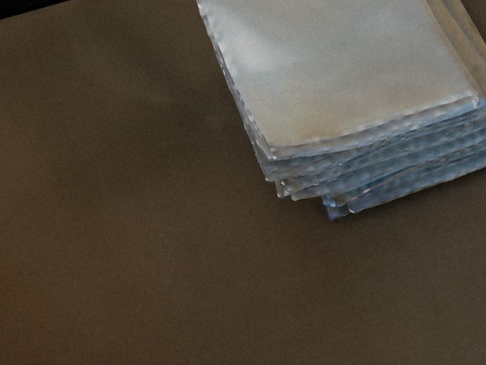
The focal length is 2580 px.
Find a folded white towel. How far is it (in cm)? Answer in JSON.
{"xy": [397, 70], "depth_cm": 176.3}
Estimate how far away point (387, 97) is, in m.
1.746
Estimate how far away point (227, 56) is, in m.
1.765
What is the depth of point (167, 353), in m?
1.727
